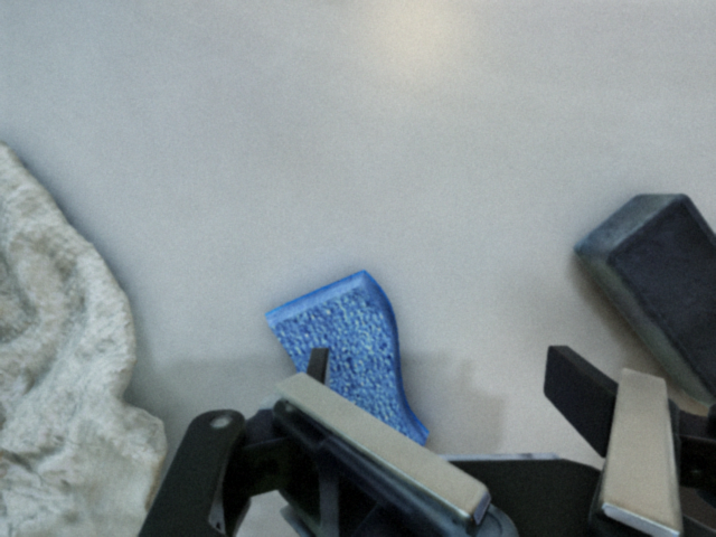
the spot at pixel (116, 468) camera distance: 20.5cm.
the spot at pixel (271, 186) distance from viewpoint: 21.8cm.
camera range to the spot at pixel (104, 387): 18.7cm.
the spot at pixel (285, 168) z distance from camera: 21.6cm.
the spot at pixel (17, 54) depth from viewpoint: 20.4cm.
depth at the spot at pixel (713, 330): 20.6cm.
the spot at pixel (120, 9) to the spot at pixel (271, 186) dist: 11.6cm.
